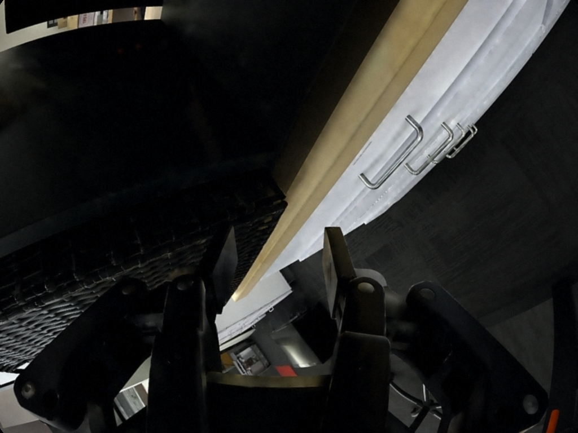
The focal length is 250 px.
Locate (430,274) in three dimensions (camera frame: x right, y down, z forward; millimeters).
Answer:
(671, 277, 1019)

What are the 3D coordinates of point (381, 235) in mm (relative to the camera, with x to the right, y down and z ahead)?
(465, 95, 1184)

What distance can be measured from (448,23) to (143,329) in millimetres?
231

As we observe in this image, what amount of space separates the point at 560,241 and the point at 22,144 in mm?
1262

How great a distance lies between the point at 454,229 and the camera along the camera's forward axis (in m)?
0.873

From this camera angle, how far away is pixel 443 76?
0.198 metres

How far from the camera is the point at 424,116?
0.888 feet

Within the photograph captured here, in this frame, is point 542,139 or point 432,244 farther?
point 432,244

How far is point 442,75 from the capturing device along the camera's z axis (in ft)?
0.633

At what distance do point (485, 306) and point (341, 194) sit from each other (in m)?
1.042

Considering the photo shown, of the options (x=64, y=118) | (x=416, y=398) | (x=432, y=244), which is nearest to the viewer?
(x=64, y=118)

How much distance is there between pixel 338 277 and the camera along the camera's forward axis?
7.9 centimetres

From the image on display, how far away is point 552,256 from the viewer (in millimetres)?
542

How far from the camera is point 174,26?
0.256 metres

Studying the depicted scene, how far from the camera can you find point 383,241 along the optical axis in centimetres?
118.4

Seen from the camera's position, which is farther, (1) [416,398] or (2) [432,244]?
(1) [416,398]

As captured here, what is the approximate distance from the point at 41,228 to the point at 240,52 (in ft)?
0.626
